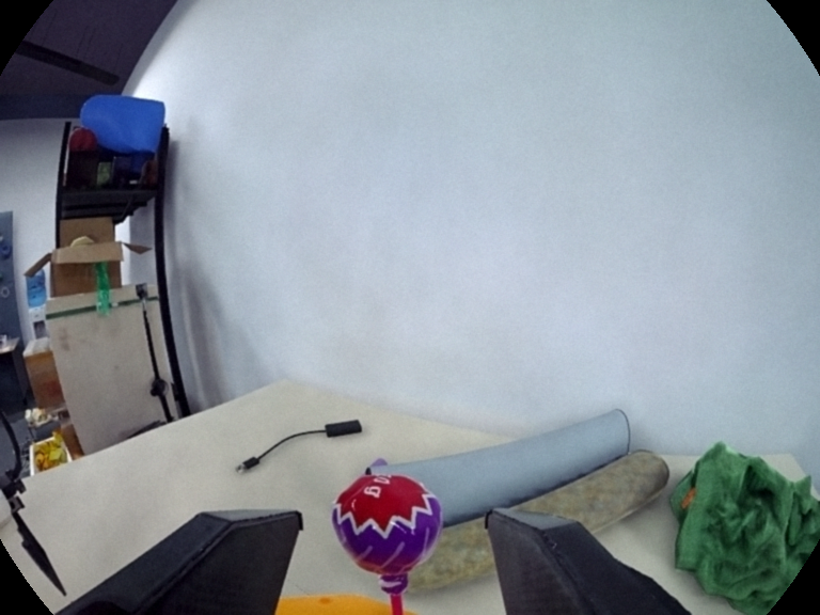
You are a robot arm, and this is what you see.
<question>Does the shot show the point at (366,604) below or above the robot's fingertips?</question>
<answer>below</answer>
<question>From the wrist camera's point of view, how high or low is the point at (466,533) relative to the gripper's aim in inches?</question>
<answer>5.7 inches down</answer>
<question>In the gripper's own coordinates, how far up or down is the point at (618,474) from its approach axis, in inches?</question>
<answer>4.9 inches down</answer>
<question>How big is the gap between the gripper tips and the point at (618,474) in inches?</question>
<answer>15.2 inches</answer>
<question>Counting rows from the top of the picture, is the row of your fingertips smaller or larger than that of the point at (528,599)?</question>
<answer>smaller</answer>
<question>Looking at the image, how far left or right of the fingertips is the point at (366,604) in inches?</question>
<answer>0.4 inches left</answer>
